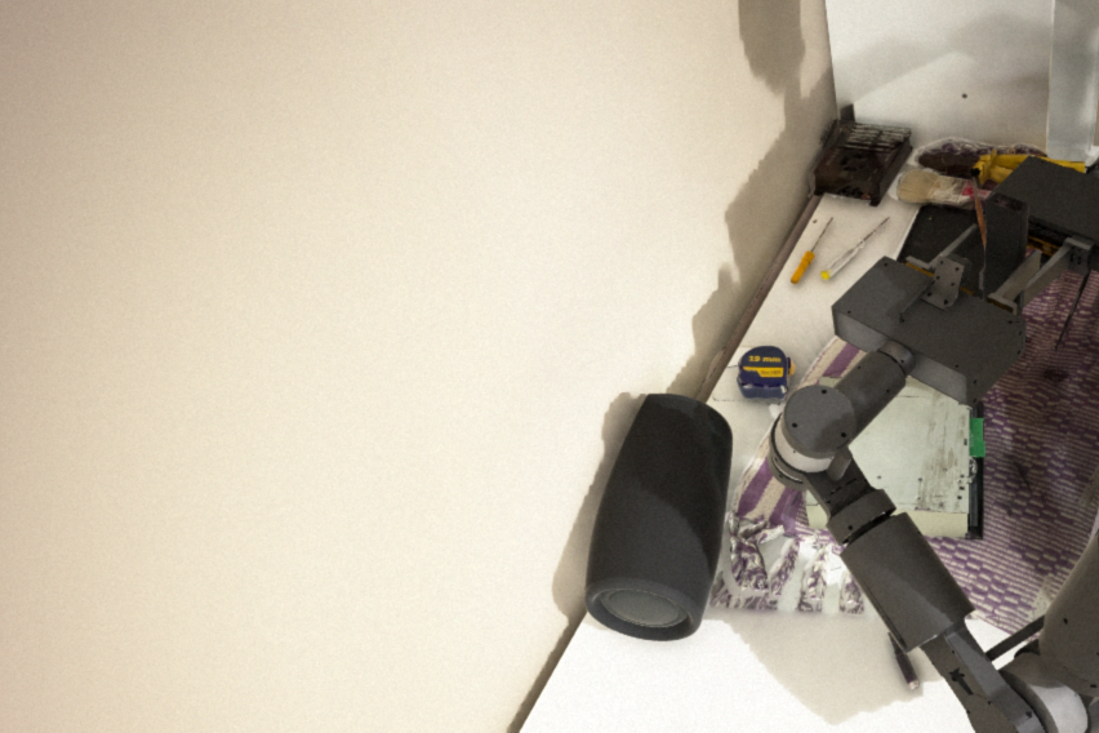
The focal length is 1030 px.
Operator: I need the width of the blue tape measure. Reply in plain English.
Robot: Roughly 0.06 m.
Operator: Width of the black speaker please. Reply in plain English.
Robot: Probably around 0.13 m.
Operator: Straight-line distance, the wide paint stained brush at x=943, y=185 to the blue tape measure at x=753, y=382? Reply in plain English.
Robot: The distance is about 0.41 m.
